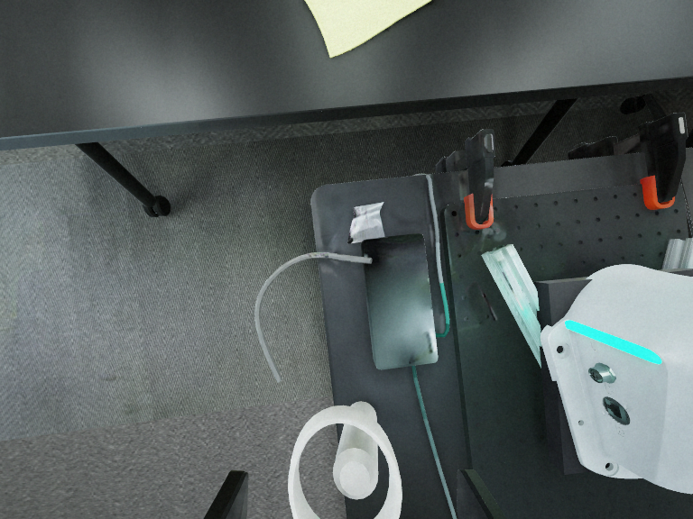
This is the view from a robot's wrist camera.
Would the gripper have to move left or right to meet pixel (x=688, y=429)?
(1) left
(2) right
Answer: (2) right
What planar nudge makes the fingers point straight at pixel (x=664, y=312)?
(1) left 25.4cm and up 5.6cm
(2) right 25.4cm and down 5.6cm
(3) left 25.4cm and down 5.6cm
(4) right 25.4cm and up 5.6cm
Answer: (4) right 25.4cm and up 5.6cm
What is the remaining forward travel for the fingers to reach the power supply at pixel (x=383, y=286)?
(1) 2.1cm
(2) 4.2cm
(3) 17.2cm
(4) 8.5cm
Answer: (3) 17.2cm
Looking at the wrist feed, should the fingers be moved up or down to point at the power supply at pixel (x=383, y=286)?
(1) down
(2) up
Answer: (2) up
